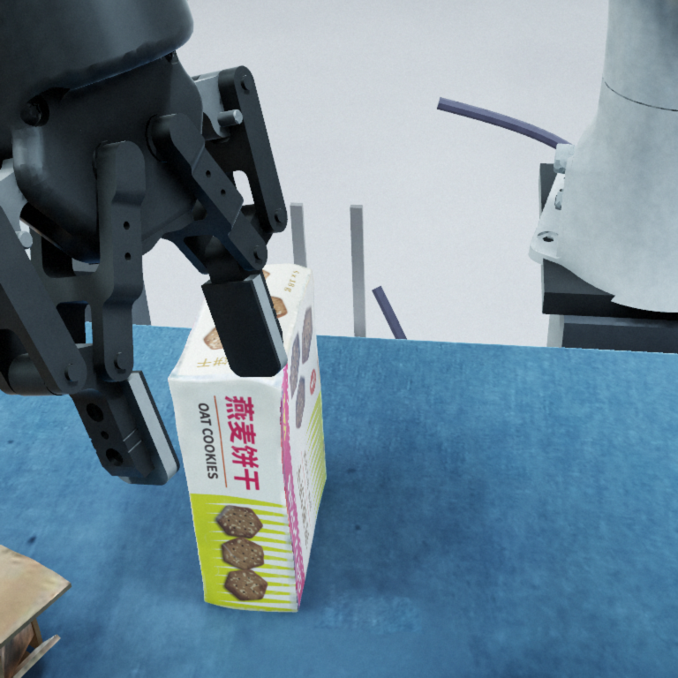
Which has the lower depth value, point (31, 222) or point (634, 321)?
Answer:
Comparing point (31, 222) and point (634, 321), the smaller distance from the camera belongs to point (31, 222).
Depth estimate for point (249, 117), please. Give it in cm.
Answer:
Measured from the camera, point (249, 117) is 36.2 cm away.
Depth of point (37, 270) from the viewer? Give it in cm.
Answer:
The depth of point (37, 270) is 31.3 cm.
Is the separation between point (659, 310) and the camera under 30 cm?
Answer:
No
How far does the camera sit from point (273, 603)? Give it in cm.
Answer:
Along the camera's viewing axis, point (273, 603) is 52.9 cm out.
what's the real distance point (659, 310) to point (273, 603)
Give it in cm.
Answer:
From point (659, 310) to point (273, 603) it is 35.1 cm.
What's the camera depth reading for point (668, 272)? Give it in cm.
Answer:
The depth of point (668, 272) is 70.6 cm.
What's the length of the vector from point (668, 272) to point (249, 117)? Give it in cm.
Answer:
The Euclidean distance from point (668, 272) to point (249, 117) measures 43.0 cm.
